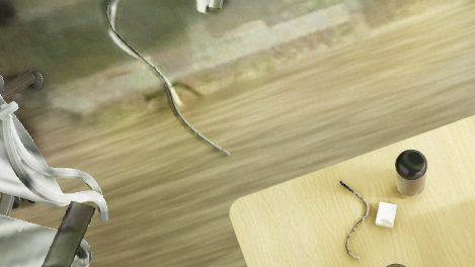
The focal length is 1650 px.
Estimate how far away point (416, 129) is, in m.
5.154
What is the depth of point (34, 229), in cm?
471.5
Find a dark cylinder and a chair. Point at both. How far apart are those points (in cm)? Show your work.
Dark cylinder: pixel (411, 166), depth ≈ 420.4 cm
Chair: pixel (22, 257), depth ≈ 469.3 cm
Offset in the image plane ≈ 108.3 cm
Depth offset = 469.3 - 420.4 = 48.9 cm
Straight-line distance = sqrt(offset in the image plane^2 + depth offset^2) = sqrt(108.3^2 + 48.9^2) = 118.8 cm
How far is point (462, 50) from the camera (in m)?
5.201
